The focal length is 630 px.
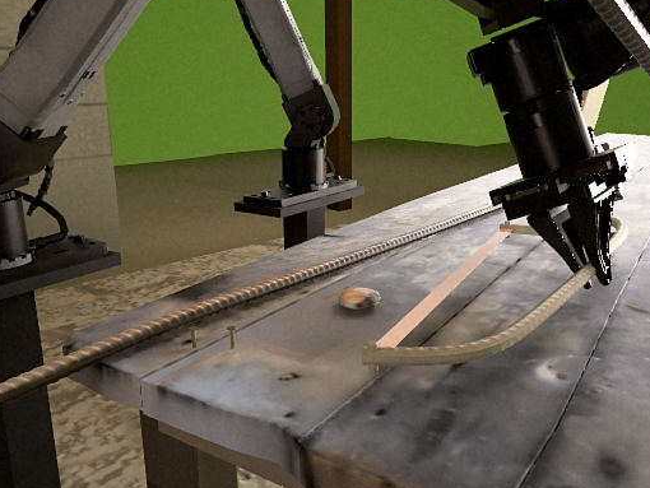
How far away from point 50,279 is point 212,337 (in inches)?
8.44

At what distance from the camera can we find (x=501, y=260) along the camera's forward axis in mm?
632

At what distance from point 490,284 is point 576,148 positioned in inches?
6.02

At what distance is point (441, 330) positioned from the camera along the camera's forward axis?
46.3cm

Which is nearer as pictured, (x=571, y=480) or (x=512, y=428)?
(x=571, y=480)

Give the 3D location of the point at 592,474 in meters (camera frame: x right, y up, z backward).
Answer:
(0.125, -0.108, -0.292)

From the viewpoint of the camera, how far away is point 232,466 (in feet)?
1.633

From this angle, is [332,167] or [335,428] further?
[332,167]

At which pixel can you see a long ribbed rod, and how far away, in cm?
(187, 316), 46.0 cm

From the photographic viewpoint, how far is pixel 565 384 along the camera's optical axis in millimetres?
381

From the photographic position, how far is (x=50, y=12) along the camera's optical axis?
1.626 feet

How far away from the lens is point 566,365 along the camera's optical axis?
1.331ft

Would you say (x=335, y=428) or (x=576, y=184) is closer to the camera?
(x=335, y=428)

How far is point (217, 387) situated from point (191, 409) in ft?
0.064

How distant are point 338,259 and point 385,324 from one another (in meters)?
0.132

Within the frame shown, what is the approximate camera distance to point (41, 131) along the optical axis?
0.529 metres

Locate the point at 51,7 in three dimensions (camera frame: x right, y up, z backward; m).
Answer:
(-0.211, 0.183, -0.494)

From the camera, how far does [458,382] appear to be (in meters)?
0.385
